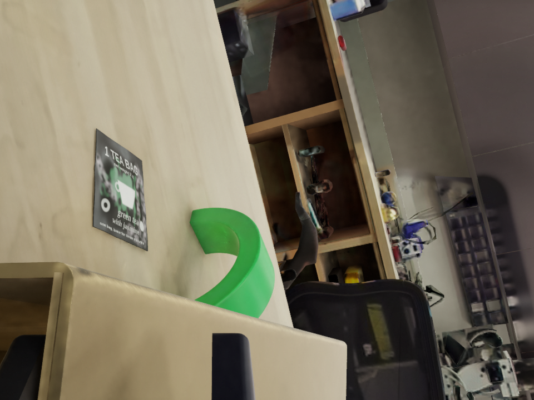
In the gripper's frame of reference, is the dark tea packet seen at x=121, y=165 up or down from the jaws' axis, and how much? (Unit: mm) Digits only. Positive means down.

40

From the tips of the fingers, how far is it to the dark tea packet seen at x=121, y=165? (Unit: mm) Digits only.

324

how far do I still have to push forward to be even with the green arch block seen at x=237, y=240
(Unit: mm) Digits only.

375

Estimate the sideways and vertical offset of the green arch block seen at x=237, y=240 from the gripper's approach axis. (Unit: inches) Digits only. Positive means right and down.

1.7, 4.8

